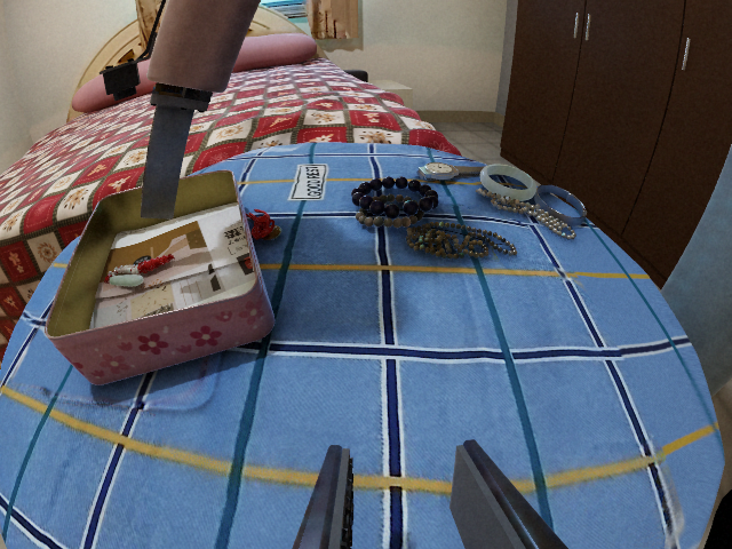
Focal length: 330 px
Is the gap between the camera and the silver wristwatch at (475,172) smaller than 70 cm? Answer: Yes.
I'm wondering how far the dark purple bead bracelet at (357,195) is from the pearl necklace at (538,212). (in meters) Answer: 0.192
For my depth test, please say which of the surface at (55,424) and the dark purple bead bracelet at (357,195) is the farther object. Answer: dark purple bead bracelet at (357,195)
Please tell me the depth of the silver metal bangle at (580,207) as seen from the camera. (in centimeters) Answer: 33.4
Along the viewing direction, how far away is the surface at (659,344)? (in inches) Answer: 7.5
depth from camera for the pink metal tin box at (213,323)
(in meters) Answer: 0.182
